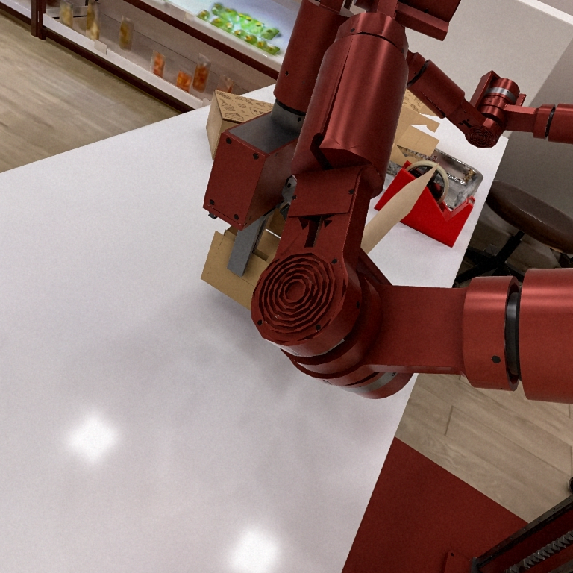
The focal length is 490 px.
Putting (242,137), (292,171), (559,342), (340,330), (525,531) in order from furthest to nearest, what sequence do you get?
1. (525,531)
2. (242,137)
3. (292,171)
4. (340,330)
5. (559,342)

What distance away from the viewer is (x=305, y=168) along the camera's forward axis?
30.5cm

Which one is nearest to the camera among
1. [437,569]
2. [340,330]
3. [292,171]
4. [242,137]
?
[340,330]

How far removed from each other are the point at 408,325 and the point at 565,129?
0.76m

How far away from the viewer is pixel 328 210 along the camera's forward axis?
28.4 cm

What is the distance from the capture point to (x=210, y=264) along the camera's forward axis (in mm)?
570

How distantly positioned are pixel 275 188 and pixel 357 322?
204 mm

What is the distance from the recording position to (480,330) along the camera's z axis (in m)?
0.24

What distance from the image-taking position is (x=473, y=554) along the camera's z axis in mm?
1057

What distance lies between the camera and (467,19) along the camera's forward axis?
1.51 meters

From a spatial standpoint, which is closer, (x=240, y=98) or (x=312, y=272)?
(x=312, y=272)

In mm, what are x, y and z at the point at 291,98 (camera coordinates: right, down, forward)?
(4, -158, 409)

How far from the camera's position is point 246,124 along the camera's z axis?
410 millimetres

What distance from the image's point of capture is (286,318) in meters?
0.27

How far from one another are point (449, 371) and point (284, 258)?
0.364 ft

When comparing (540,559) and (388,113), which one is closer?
(388,113)

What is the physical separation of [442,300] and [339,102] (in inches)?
5.16

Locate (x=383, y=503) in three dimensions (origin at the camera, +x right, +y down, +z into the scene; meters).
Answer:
(0.214, 0.479, 1.077)

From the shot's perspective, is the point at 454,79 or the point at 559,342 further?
the point at 454,79

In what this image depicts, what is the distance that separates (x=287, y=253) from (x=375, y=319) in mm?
64

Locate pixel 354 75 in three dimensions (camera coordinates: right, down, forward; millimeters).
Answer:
(41, -128, 297)

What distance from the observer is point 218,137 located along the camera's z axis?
2.737ft

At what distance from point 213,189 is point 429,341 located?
232 millimetres
